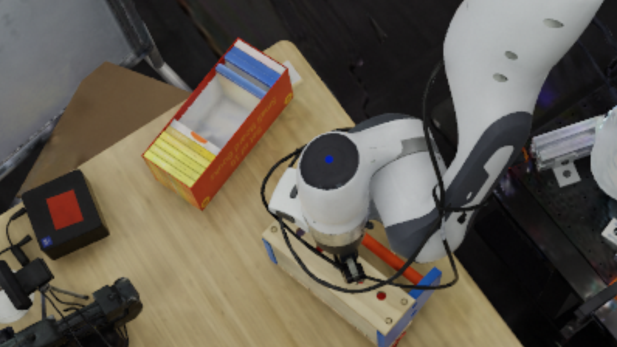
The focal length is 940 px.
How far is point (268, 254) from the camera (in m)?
1.528
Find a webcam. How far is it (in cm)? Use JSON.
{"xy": [39, 278], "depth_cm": 145.8}
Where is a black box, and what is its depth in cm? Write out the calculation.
Location: (61, 217)
Endpoints: (49, 181), (79, 249)
Size in the image = √((79 - 49)² + (249 - 181)²) = 74 px
True size ≈ 12.6 cm
Distance = focal length × true size / size in the image = 940 × 12.6 / 74 = 160.1 cm
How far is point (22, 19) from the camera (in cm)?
201.0
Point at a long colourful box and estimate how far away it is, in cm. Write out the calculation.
Location: (203, 113)
Endpoints: (188, 97), (252, 148)
Size in the image = √((252 - 188)² + (148 - 97)²) = 82 px
True size ≈ 13.7 cm
Distance = focal length × true size / size in the image = 940 × 13.7 / 82 = 157.0 cm
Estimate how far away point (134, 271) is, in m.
1.588
